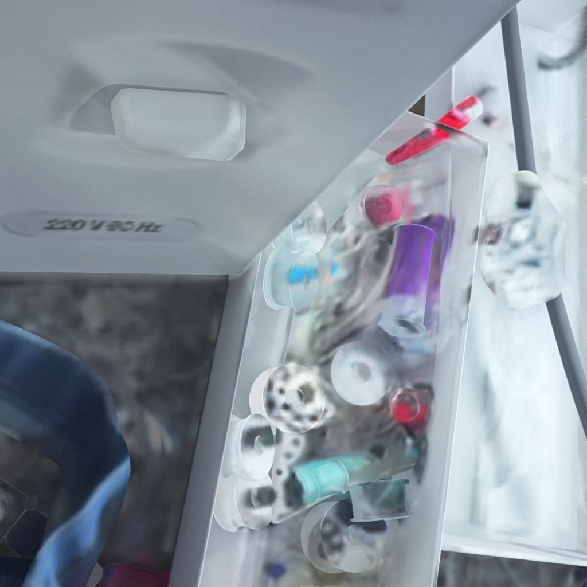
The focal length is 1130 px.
- How far back from the lens is the white bobbin near x=361, y=364? Answer in cm. Return JSON.
- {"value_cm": 35.7}
- distance from camera to the translucent bobbin near x=348, y=552? Answer in cm. Return JSON.
- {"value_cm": 34.5}
- Who is nearer to the camera, point x=261, y=157 or the speckled bobbin near x=310, y=410? Return JSON.
- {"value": "point x=261, y=157"}
- Compute the norm of the vector from the translucent bobbin near x=348, y=552 to the speckled bobbin near x=310, y=410. Answer in cm. Return JSON.
- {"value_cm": 4.5}
- What's the 3D distance the white bobbin near x=361, y=364 to the purple thread spool near x=404, y=314? Answer in cm. Return JSON.
- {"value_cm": 2.1}
- Checking: how far is the teal cylinder near x=327, y=479 from my camera right now? Answer in cm. Return JSON.
- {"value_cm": 34.2}
- Please verify whether the lens is less than 10 cm from point x=206, y=546. Return JSON.
- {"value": false}
- Looking at this photo, what's the depth of the purple thread spool near x=404, y=314? Answer in cm. Return JSON.
- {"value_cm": 35.6}
